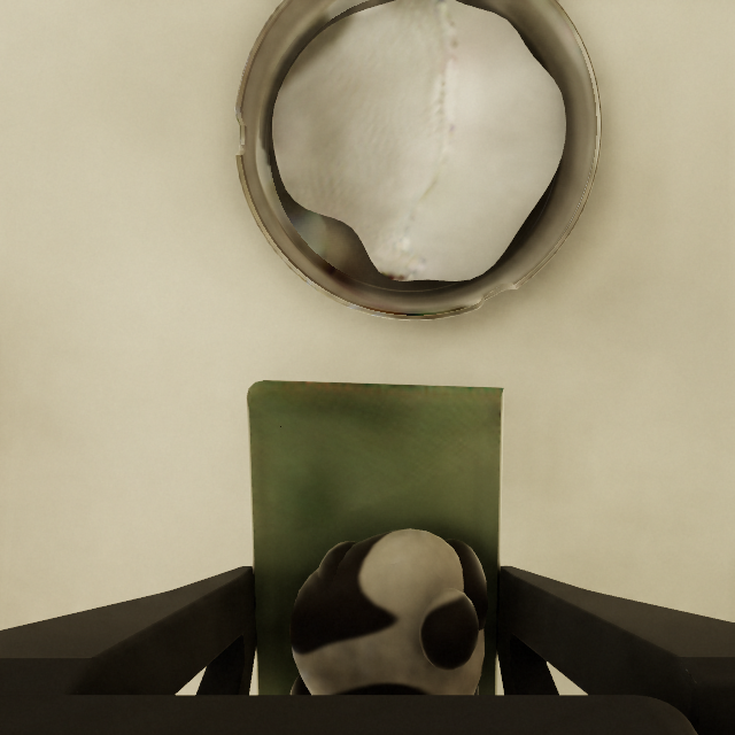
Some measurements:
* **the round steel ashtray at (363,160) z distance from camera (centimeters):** 18.7
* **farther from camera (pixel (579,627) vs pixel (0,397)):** pixel (0,397)
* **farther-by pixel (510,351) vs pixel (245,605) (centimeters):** 8.0
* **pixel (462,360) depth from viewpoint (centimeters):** 20.7
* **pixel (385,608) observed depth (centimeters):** 11.0
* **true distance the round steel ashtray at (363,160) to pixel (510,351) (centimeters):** 6.6
